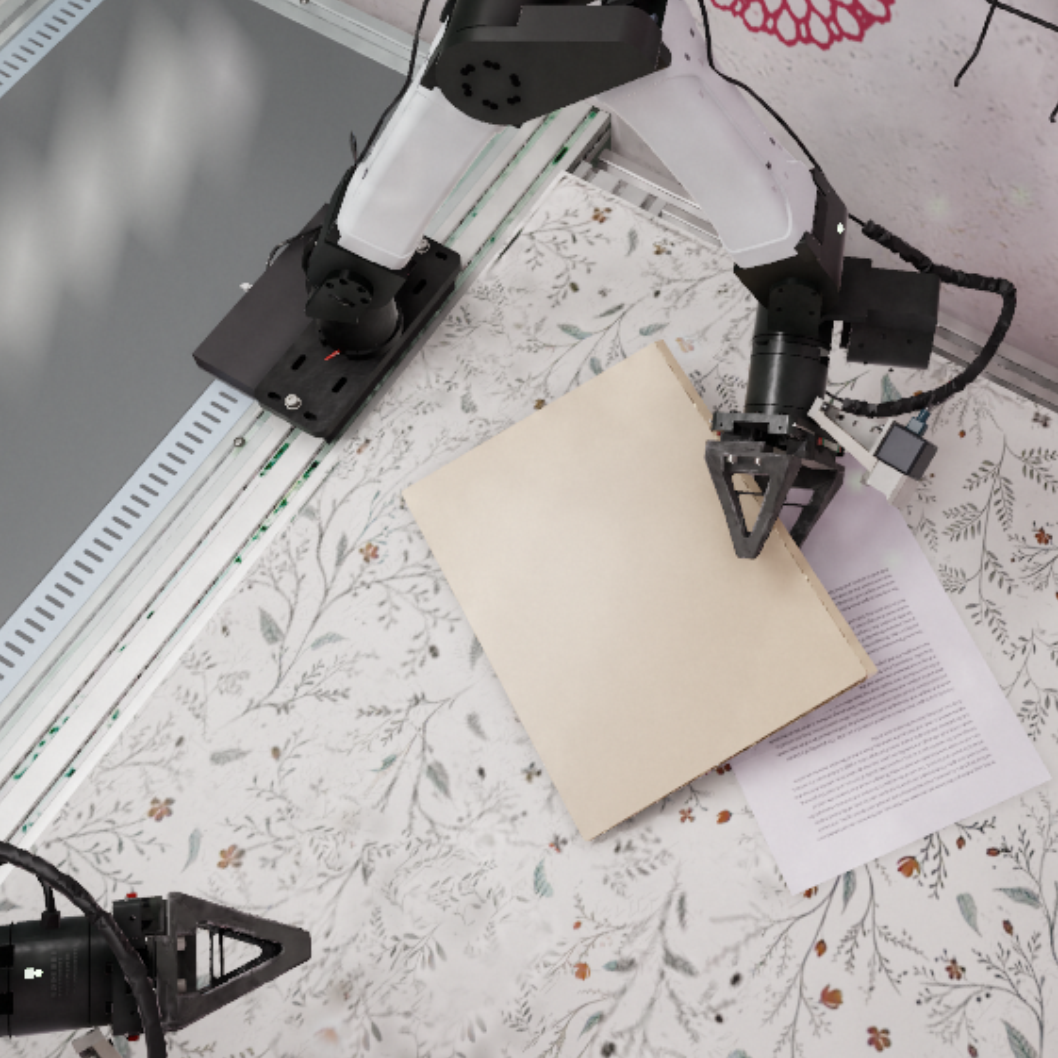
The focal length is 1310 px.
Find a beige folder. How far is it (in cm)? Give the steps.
Location: (732, 657)
Opposite edges: (532, 413), (732, 758)
Size in pixels = sqrt((732 - 532)**2 + (758 - 413)**2) = 399 px
True size ~ 31.1 cm
Distance from the camera = focal length * true size / size in pixels = 1310 * 31.1 / 399 = 102.1 cm
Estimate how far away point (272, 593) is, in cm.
99.2
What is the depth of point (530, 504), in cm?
100.2
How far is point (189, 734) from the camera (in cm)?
94.5
